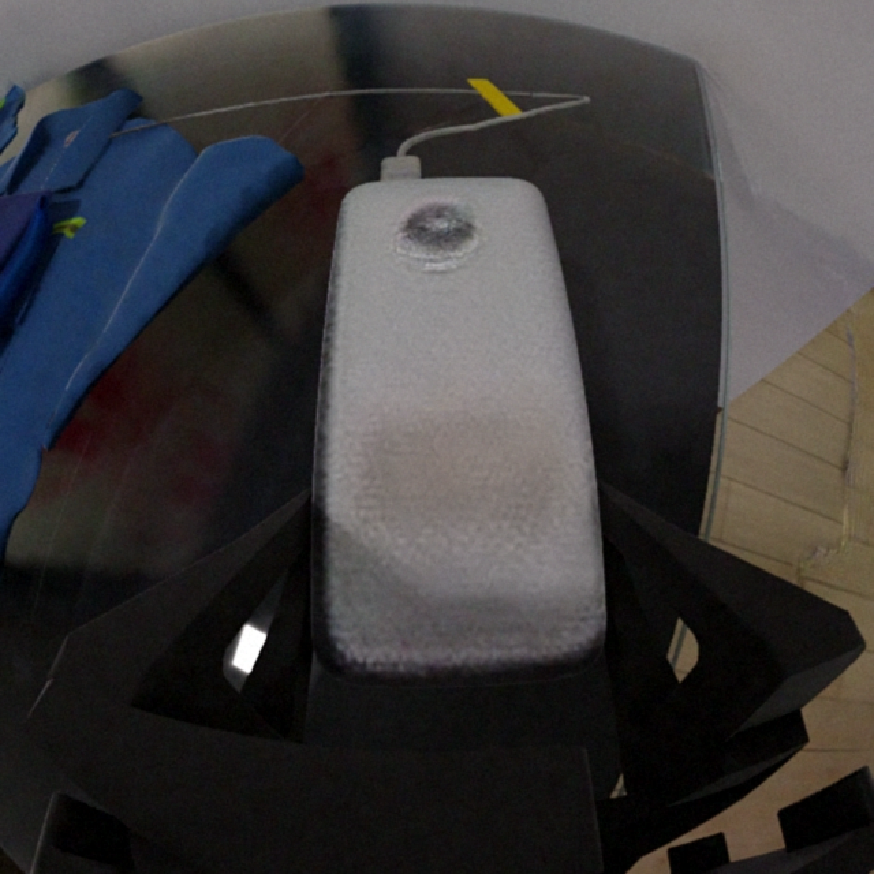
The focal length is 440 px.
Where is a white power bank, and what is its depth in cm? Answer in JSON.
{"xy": [471, 556], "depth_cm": 9.8}
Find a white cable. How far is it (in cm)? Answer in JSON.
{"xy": [500, 103], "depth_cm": 19.8}
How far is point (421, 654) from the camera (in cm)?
9.1
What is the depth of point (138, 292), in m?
0.17
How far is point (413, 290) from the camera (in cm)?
12.0
